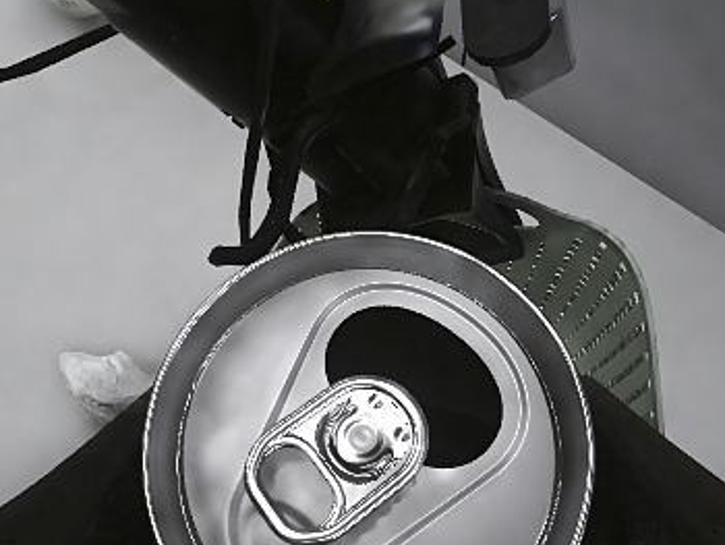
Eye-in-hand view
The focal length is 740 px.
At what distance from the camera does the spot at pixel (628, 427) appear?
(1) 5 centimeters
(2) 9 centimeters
2

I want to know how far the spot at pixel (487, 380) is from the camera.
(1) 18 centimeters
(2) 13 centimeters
2

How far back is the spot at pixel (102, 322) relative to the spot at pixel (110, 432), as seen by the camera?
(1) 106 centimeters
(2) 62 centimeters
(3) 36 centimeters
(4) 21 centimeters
3

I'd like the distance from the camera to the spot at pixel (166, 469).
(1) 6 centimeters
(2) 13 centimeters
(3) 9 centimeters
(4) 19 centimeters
3

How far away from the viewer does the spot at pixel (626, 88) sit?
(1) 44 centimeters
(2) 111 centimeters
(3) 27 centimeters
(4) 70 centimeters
1

